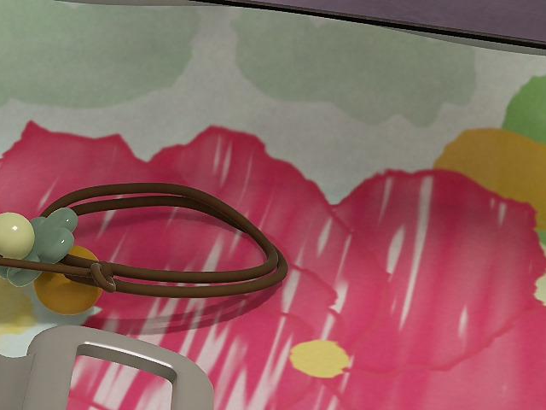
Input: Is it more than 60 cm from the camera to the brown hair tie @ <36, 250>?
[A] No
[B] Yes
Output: [A]
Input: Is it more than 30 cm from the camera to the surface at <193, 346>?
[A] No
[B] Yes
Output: [B]
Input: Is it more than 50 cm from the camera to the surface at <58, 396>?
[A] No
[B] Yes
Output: [A]
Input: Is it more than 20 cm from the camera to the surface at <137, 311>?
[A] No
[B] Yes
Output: [B]
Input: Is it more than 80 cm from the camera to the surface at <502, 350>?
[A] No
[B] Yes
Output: [A]
